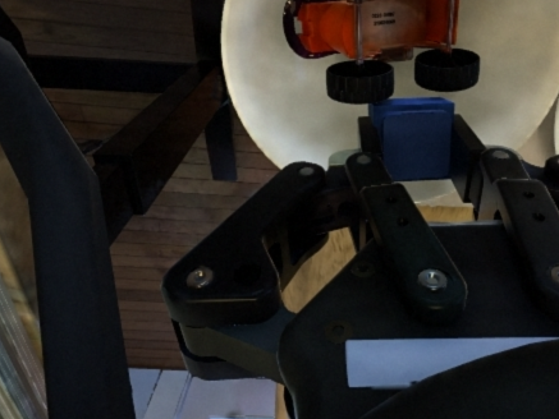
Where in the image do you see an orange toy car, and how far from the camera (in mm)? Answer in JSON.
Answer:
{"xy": [366, 33], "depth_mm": 155}

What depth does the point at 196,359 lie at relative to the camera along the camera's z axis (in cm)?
9.6

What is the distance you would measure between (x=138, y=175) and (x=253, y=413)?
149.4cm

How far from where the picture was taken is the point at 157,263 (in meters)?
1.581

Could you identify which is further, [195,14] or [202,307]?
[195,14]

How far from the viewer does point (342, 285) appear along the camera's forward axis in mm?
84

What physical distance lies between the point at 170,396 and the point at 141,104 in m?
1.244

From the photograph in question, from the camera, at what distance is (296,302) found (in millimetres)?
296

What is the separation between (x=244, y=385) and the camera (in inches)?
74.80

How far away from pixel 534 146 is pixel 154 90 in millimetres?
995

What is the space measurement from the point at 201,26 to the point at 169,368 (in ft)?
5.022

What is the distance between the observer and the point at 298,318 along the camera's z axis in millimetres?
79

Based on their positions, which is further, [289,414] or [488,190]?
[488,190]

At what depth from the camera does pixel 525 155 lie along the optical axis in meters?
0.203

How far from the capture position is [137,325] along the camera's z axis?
1.791 m

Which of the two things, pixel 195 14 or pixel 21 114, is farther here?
pixel 195 14

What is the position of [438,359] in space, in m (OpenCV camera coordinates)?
(0.027, 0.025, 0.067)

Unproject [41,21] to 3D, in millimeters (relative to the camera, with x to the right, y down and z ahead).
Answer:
(-617, -510, 1100)
